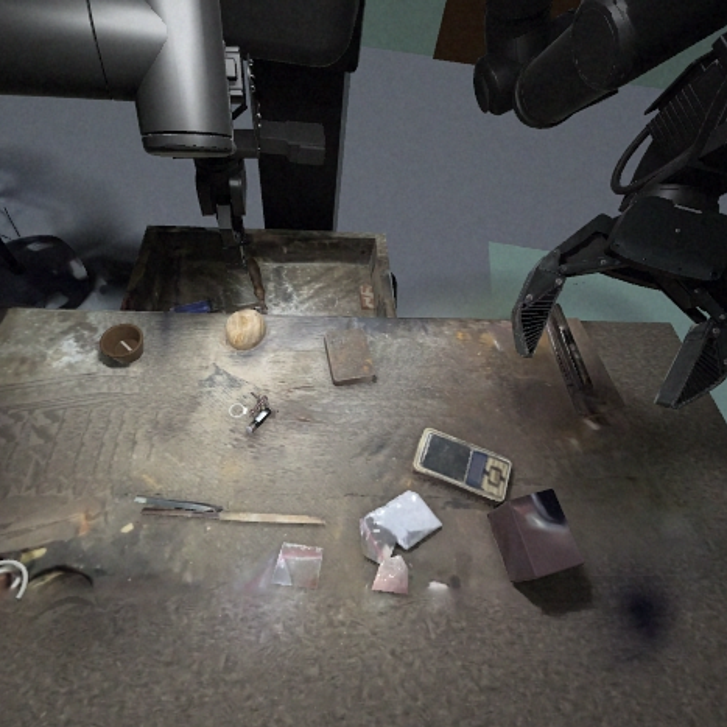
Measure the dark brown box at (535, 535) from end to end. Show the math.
Actual size ≈ 8.3 cm
Edge pixels: (498, 549), (567, 524)
Apparent size = √((567 - 498)² + (549 - 524)²) = 73 px
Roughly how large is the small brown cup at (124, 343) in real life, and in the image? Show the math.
Actual size ≈ 6.0 cm
Edge pixels: (99, 343), (142, 343)
Apparent size = 142 - 99 = 43 px
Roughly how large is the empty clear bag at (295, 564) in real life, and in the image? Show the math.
Actual size ≈ 5.0 cm
Edge pixels: (277, 562), (320, 568)
Apparent size = √((320 - 277)² + (568 - 562)²) = 43 px
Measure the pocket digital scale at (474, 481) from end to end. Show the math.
Actual size ≈ 11.9 cm
Edge pixels: (415, 448), (507, 483)
Apparent size = √((507 - 415)² + (483 - 448)²) = 98 px
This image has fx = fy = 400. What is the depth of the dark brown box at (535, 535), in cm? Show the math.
Depth = focal length × actual size / apparent size = 400 × 8.3 / 73 = 45.5 cm
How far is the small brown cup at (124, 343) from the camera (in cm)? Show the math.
Depth = focal length × actual size / apparent size = 400 × 6.0 / 43 = 55.8 cm
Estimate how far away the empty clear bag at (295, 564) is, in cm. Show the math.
Depth = focal length × actual size / apparent size = 400 × 5.0 / 43 = 46.5 cm
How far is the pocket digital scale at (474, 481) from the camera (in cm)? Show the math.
Depth = focal length × actual size / apparent size = 400 × 11.9 / 98 = 48.6 cm
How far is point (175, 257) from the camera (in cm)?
83.7
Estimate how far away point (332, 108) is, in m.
0.64
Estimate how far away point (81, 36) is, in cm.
27.2
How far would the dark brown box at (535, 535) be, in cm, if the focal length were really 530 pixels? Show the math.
Depth = focal length × actual size / apparent size = 530 × 8.3 / 73 = 60.3 cm
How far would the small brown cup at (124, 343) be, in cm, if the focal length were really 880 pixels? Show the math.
Depth = focal length × actual size / apparent size = 880 × 6.0 / 43 = 122.8 cm
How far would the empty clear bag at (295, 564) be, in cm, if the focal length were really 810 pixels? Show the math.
Depth = focal length × actual size / apparent size = 810 × 5.0 / 43 = 94.2 cm
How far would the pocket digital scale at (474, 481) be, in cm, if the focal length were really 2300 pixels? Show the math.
Depth = focal length × actual size / apparent size = 2300 × 11.9 / 98 = 279.3 cm
